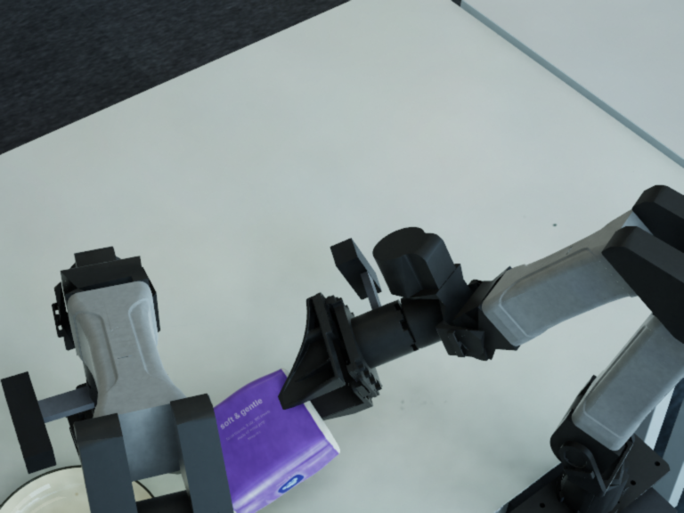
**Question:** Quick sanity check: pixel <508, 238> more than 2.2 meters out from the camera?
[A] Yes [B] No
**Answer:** [B] No

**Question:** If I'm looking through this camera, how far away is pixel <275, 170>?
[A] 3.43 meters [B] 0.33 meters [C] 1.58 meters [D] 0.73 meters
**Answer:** [C] 1.58 meters

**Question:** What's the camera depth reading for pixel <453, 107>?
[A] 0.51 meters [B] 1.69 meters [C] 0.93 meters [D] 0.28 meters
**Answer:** [B] 1.69 meters

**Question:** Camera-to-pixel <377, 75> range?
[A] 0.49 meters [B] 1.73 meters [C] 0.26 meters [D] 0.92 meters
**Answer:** [B] 1.73 meters

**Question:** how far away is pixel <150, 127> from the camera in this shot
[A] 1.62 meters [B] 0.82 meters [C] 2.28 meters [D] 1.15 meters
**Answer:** [A] 1.62 meters

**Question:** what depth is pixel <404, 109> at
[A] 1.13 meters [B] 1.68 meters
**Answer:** [B] 1.68 meters

